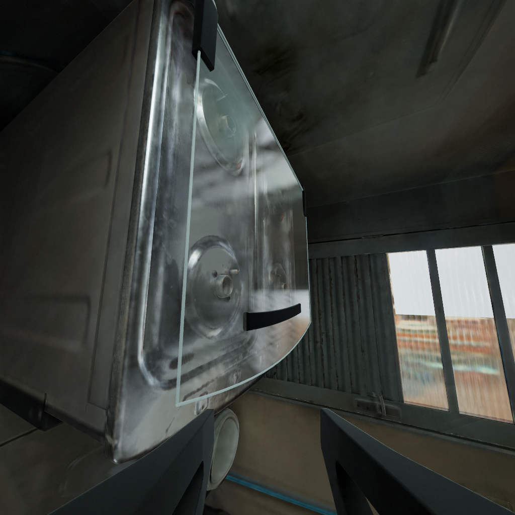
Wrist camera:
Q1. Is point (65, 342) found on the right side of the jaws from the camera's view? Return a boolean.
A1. False

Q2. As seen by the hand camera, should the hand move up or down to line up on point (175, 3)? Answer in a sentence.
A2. Pointing the TCP at point (175, 3) means moving it in the image up.

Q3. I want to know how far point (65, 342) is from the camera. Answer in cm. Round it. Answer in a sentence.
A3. From the lens, point (65, 342) is about 19 centimetres away.

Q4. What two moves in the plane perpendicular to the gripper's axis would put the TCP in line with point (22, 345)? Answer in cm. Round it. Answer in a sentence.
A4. To center point (22, 345) on the tool axis, the gripper moves 28 centimetres left and 3 centimetres down.

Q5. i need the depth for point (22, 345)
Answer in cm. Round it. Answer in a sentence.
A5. Looking through the camera, point (22, 345) is about 23 centimetres away.

